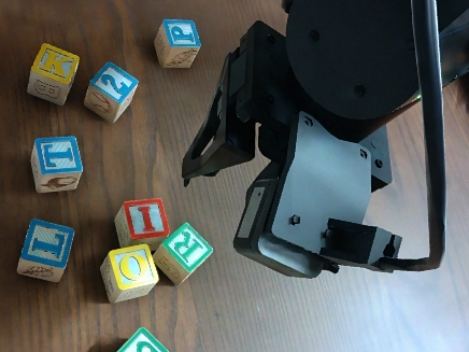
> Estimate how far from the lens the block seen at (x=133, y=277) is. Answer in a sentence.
The depth is 43.1 centimetres.
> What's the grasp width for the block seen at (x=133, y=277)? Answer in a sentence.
I'd say 4.0 centimetres.
